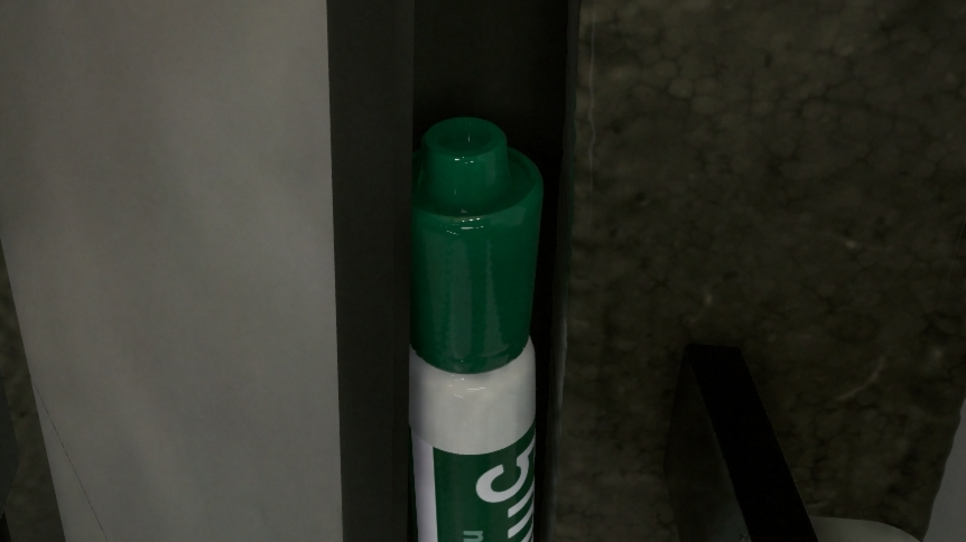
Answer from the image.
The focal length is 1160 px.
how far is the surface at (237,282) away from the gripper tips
31.2 cm
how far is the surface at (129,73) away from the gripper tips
39.2 cm
